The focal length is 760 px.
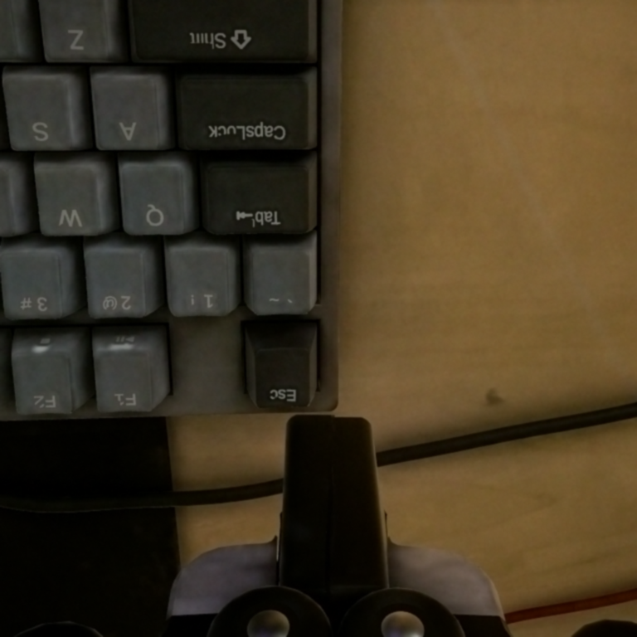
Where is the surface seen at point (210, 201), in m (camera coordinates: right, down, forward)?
(-0.025, -0.026, 0.174)

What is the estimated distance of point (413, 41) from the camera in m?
0.198

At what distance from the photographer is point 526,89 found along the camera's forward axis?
0.670 feet

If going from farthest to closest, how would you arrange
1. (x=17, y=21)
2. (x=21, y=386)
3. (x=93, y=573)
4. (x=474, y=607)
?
(x=93, y=573) → (x=21, y=386) → (x=17, y=21) → (x=474, y=607)

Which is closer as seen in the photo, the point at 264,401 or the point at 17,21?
the point at 17,21

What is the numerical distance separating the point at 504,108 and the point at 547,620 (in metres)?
0.182

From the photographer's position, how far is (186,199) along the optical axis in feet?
0.575

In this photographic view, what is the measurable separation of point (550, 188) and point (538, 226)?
11 millimetres

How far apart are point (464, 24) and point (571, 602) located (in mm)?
197

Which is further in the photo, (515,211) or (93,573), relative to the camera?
(93,573)

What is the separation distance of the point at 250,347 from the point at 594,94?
11.5cm

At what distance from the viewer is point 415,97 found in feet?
0.667

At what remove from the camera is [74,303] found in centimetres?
18.2

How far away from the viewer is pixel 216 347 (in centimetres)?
19.5

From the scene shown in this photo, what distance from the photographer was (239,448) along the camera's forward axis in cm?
24.0

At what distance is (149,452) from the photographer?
234mm

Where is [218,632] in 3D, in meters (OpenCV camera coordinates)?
(-0.009, 0.029, 0.071)

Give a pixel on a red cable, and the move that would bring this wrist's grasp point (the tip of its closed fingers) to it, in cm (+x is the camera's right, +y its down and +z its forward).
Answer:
[537, 610], offset (7.5, 8.0, 15.2)

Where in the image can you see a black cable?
(123, 501)
